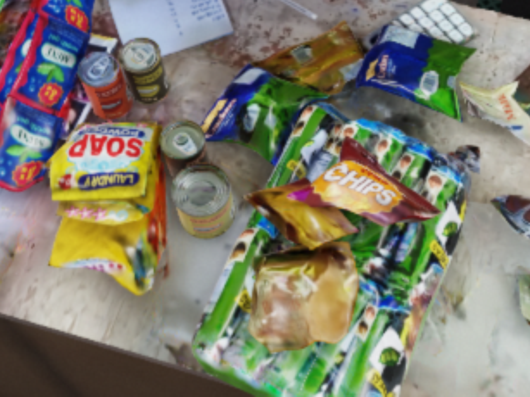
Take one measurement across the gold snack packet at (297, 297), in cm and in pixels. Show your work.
Real size ≈ 11.8 cm
Edge pixels: (250, 304), (356, 289)
Apparent size = √((356 - 250)² + (304 - 289)²) = 107 px
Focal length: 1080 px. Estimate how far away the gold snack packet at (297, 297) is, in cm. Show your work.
Depth = focal length · real size / apparent size = 1080 · 11.8 / 107 = 119.1 cm
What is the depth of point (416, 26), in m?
1.488
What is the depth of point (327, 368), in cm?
118.7
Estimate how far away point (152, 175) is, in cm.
132.4
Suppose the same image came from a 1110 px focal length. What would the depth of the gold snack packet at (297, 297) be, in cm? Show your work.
Depth = focal length · real size / apparent size = 1110 · 11.8 / 107 = 122.4 cm
